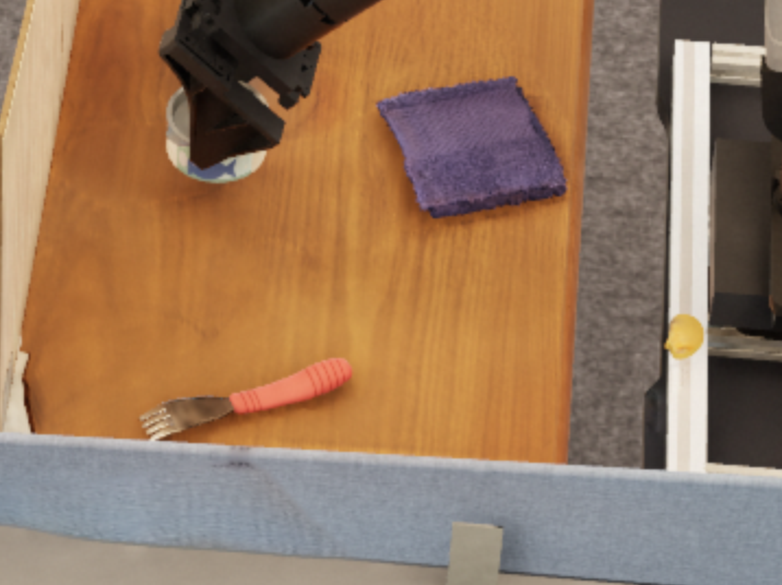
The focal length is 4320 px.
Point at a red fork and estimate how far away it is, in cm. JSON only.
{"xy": [304, 389], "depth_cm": 270.1}
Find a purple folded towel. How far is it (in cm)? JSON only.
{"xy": [490, 138], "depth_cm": 285.2}
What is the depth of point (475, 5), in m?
2.966
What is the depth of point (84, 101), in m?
2.888
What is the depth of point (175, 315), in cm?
275.6
